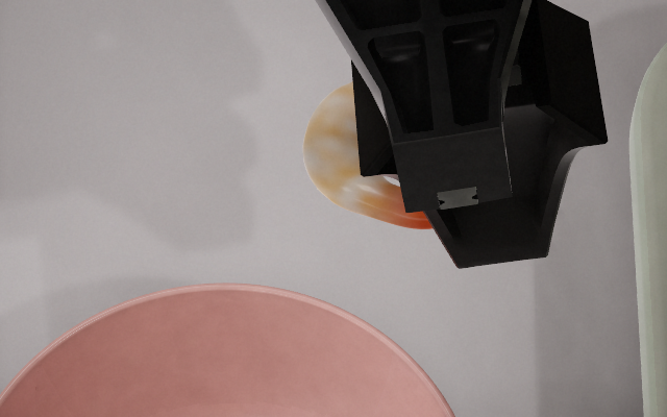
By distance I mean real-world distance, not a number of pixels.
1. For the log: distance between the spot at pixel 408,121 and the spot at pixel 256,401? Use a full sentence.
In the real scene, the spot at pixel 408,121 and the spot at pixel 256,401 are separated by 23.5 cm, point to point.
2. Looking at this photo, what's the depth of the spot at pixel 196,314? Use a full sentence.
Relative to the camera, the spot at pixel 196,314 sits at a depth of 66.9 cm.
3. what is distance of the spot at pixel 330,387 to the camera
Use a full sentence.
In this image, the depth of the spot at pixel 330,387 is roughly 68.0 cm.
